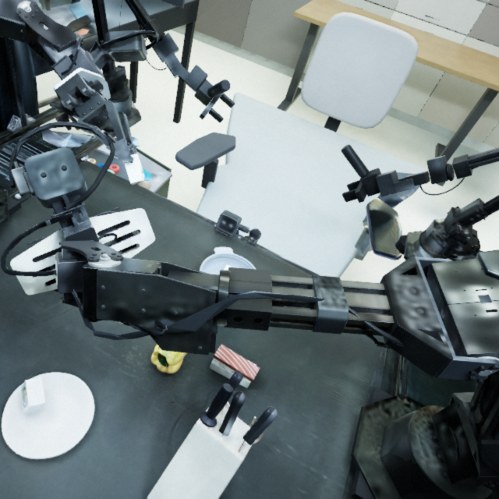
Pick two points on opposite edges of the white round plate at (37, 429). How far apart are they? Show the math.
Real size ≈ 12.2 cm
Edge pixels: (2, 415), (93, 415)
Apparent size = 93 − 2 = 91 px
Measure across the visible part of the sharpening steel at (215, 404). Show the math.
Real size ≈ 5.6 cm
Edge pixels: (205, 425), (226, 383)
Apparent size = √((226 − 205)² + (425 − 383)²) = 47 px
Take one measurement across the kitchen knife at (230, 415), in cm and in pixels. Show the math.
Real size ≈ 5.7 cm
Edge pixels: (222, 434), (242, 392)
Apparent size = √((242 − 222)² + (434 − 392)²) = 47 px
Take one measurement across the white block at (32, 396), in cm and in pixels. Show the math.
Real size ≈ 4.5 cm
Edge pixels: (30, 378), (35, 410)
Apparent size = √((35 − 30)² + (410 − 378)²) = 32 px
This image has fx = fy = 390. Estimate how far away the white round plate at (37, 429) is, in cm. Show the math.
Distance from the camera = focal length × real size ÷ apparent size = 390 × 12.2 ÷ 91 = 52.3 cm
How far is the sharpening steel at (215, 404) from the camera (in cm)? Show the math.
Distance from the camera = focal length × real size ÷ apparent size = 390 × 5.6 ÷ 47 = 46.5 cm
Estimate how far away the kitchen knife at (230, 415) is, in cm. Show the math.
Distance from the camera = focal length × real size ÷ apparent size = 390 × 5.7 ÷ 47 = 47.3 cm
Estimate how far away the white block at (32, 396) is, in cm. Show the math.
Distance from the camera = focal length × real size ÷ apparent size = 390 × 4.5 ÷ 32 = 54.8 cm
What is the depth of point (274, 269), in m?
0.863
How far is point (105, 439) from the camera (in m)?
0.561
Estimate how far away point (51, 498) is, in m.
0.501
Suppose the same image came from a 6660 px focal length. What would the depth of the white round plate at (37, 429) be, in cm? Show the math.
Distance from the camera = focal length × real size ÷ apparent size = 6660 × 12.2 ÷ 91 = 892.9 cm
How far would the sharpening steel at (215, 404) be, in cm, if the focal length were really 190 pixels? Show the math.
Distance from the camera = focal length × real size ÷ apparent size = 190 × 5.6 ÷ 47 = 22.6 cm
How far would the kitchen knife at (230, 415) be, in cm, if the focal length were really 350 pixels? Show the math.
Distance from the camera = focal length × real size ÷ apparent size = 350 × 5.7 ÷ 47 = 42.4 cm
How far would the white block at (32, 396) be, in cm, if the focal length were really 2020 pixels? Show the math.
Distance from the camera = focal length × real size ÷ apparent size = 2020 × 4.5 ÷ 32 = 284.1 cm
